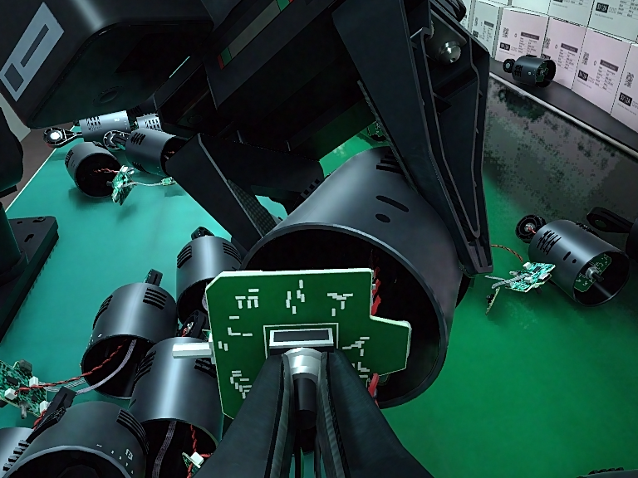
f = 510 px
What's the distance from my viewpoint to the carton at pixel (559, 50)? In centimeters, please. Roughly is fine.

I'd say 105 cm.

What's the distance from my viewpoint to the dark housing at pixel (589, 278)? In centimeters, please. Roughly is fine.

I'd say 44 cm.

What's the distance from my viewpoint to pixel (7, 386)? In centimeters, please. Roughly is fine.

I'd say 32 cm.

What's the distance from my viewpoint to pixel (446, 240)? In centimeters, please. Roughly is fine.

I'd say 13 cm.

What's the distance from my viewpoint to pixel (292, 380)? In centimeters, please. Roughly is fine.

I'd say 9 cm.

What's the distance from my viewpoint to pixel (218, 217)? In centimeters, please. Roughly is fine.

I'd say 17 cm.

